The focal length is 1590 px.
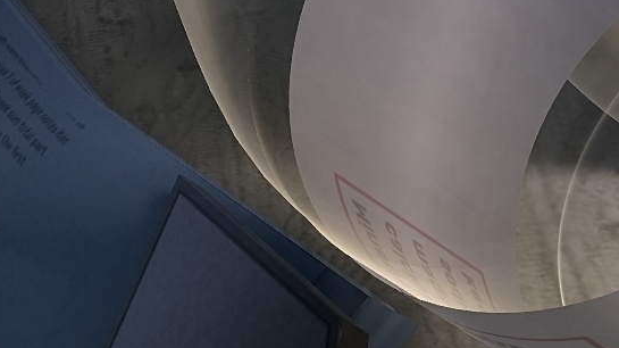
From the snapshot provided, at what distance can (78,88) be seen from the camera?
0.436m

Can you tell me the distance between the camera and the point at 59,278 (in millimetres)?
397

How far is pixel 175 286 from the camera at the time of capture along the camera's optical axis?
1.159ft

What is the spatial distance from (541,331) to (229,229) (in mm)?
213

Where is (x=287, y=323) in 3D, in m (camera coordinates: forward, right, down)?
(0.327, -0.004, 0.031)

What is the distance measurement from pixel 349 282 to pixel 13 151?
0.133 meters

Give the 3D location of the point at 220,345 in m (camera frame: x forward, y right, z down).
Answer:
(0.337, -0.019, 0.036)

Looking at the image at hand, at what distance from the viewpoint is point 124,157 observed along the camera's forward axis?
40.3 cm

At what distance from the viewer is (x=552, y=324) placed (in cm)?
13.8

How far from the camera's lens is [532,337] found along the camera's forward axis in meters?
0.143

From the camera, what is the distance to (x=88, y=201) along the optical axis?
0.402 metres

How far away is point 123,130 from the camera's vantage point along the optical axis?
0.411m

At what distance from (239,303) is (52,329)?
72 mm

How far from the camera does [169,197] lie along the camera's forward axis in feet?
1.202

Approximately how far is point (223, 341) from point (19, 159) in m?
0.115

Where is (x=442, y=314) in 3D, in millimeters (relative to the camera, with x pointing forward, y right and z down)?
(148, 12, 13)
